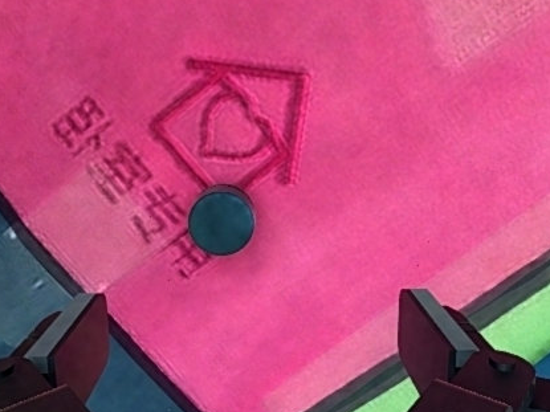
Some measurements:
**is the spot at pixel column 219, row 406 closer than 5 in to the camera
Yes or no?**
No.

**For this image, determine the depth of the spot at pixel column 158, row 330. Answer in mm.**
258

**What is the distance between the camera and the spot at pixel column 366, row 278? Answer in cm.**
25.5

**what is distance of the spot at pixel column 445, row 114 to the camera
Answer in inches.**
9.3

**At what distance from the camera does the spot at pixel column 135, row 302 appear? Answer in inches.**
10.0

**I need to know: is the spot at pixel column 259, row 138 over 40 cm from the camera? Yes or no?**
No.

